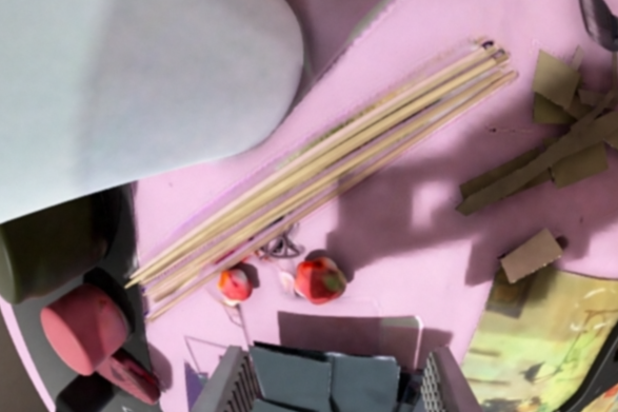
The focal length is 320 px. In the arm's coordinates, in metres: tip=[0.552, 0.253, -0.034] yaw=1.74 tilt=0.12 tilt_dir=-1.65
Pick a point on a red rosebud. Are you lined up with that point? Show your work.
Red rosebud: pixel (330, 280)
Where the gripper would land: (352, 294)
Error right in the image ≈ -0.010 m
Error up in the image ≈ 0.014 m
Image right, in the arm's axes = (cos(yaw), sin(yaw)) = (cos(1.74), sin(1.74)) = (-0.168, 0.986)
Image up, in the arm's axes = (-sin(yaw), cos(yaw)) = (-0.986, -0.168)
Move = error right × image right + error up × image up = -0.010 × (-0.168, 0.986) + 0.014 × (-0.986, -0.168) = (-0.012, -0.012) m
Target = tip + move = (0.552, 0.253) + (-0.012, -0.012) = (0.540, 0.241) m
Length of the move = √((-0.012)² + (-0.012)²) = 0.017 m
Lined up (within 0.02 m)? 0.017 < 0.02, so yes
